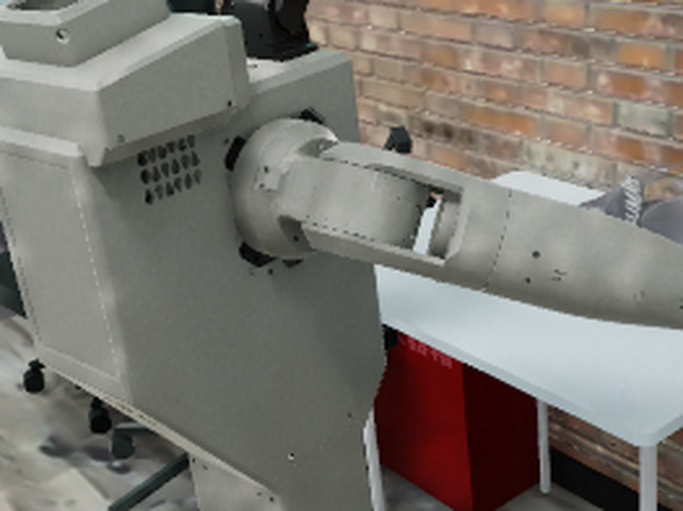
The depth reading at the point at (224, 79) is 40.2 inches.
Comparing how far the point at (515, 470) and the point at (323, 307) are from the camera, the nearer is the point at (323, 307).
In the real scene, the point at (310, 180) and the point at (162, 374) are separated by 10.1 inches, point to point.
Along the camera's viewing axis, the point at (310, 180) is 42.2 inches out.
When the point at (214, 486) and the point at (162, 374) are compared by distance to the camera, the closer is the point at (162, 374).
